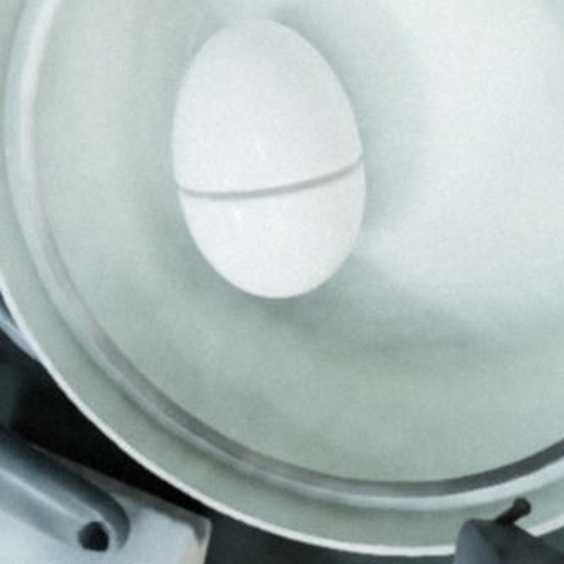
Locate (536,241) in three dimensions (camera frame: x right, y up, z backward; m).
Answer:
(0.053, 0.009, -0.160)

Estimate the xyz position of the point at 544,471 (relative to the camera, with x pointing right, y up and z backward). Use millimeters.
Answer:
(42, -30, -128)

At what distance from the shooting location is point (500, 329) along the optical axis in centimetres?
16.6

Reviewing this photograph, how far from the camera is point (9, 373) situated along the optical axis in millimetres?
235

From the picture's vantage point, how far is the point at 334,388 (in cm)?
16.7

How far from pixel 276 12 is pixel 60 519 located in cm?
12.8

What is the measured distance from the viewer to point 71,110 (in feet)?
0.462

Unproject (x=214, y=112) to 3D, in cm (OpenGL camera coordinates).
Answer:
(-1.2, 3.0, -13.4)

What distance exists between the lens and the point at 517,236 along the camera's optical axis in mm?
161

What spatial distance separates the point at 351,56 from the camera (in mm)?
154

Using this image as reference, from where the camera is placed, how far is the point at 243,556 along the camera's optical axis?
0.781 feet

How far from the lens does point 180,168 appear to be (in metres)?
0.143

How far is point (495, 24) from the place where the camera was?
0.142 m
